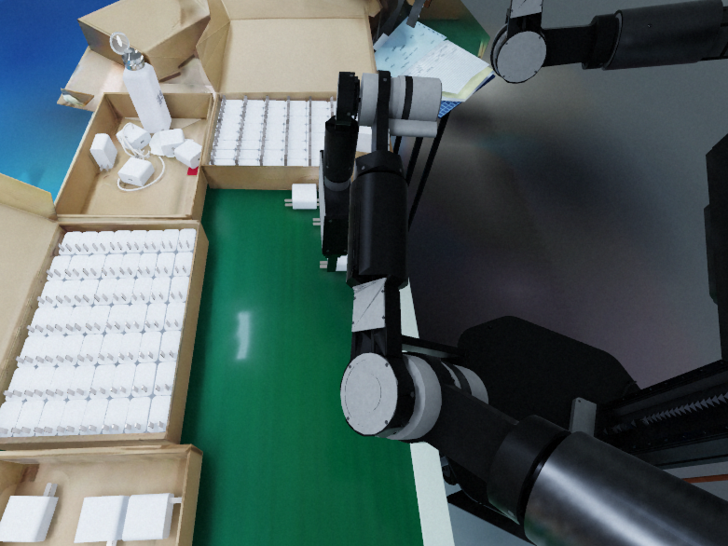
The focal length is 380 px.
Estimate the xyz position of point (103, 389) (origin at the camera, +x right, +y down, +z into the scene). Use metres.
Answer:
(-0.368, 0.164, 0.489)

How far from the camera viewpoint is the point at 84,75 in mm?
946

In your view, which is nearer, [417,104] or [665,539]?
[665,539]

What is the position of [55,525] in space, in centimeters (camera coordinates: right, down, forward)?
(-40.4, 33.1, 43.6)

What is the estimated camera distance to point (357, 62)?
95.7cm

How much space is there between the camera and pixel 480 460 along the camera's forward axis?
314 millimetres

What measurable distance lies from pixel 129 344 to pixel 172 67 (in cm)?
75.1

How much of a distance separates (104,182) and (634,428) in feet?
4.101

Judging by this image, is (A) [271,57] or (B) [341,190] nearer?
(B) [341,190]

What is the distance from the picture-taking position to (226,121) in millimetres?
841

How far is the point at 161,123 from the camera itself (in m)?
0.844

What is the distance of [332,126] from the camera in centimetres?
48.9

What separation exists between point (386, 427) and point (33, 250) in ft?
2.123

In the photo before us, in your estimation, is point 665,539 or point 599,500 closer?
point 665,539

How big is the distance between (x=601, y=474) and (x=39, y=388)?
652 mm

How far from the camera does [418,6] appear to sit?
0.680m

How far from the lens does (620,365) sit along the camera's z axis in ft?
3.660
